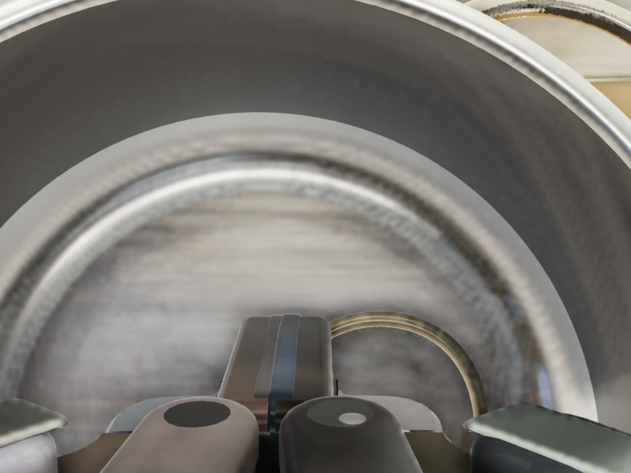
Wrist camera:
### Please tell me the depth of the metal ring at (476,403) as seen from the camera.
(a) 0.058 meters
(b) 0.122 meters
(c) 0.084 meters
b

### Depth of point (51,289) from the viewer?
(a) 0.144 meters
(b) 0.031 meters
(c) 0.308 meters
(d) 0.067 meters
a

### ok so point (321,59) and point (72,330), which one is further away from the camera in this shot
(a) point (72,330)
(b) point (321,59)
a

